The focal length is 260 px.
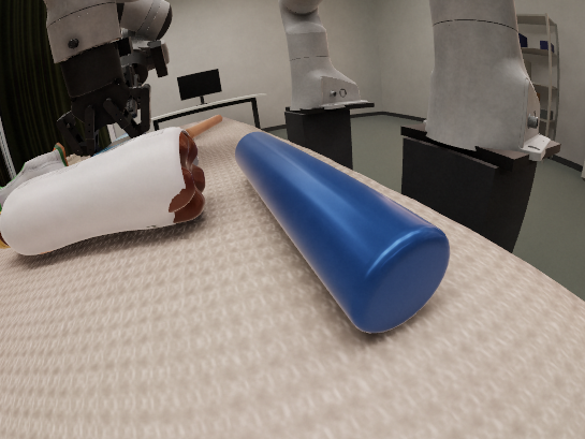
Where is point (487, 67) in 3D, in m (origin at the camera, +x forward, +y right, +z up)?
(0.179, 0.197, 0.152)

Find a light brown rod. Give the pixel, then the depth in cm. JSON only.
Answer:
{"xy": [194, 133], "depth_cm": 48.7}

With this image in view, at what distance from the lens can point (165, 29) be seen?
1.484ft

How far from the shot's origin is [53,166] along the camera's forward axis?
0.896 feet

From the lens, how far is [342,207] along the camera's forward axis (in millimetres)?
78

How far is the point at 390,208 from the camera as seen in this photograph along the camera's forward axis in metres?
0.07

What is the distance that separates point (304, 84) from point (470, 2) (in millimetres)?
496

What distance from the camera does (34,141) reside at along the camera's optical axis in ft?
1.93

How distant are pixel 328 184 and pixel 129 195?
109mm

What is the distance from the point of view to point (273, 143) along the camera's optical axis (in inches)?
6.21

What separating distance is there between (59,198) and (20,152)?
38.53 inches

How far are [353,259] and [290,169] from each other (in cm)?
6.2

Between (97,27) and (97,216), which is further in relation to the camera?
(97,27)

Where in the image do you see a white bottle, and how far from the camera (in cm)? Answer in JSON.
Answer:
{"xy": [130, 188], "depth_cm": 12.5}

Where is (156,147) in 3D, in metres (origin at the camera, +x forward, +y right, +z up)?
(0.127, -0.075, 0.039)

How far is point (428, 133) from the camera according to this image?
273mm

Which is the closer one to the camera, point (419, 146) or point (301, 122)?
point (419, 146)

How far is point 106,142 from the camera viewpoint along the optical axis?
0.92 metres

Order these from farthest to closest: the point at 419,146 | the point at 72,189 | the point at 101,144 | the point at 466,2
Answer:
the point at 101,144, the point at 419,146, the point at 466,2, the point at 72,189
